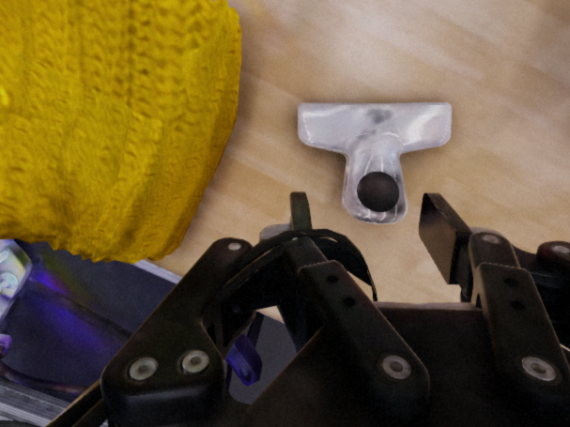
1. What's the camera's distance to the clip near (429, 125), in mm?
204 millimeters.
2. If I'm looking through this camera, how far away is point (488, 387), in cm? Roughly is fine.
8 centimeters.
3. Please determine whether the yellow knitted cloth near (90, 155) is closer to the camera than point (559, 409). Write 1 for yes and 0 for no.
0
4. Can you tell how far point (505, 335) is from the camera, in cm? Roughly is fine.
8 centimeters.
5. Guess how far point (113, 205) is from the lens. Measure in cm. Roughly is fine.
20 centimeters.
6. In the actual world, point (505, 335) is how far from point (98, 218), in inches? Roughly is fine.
8 inches.
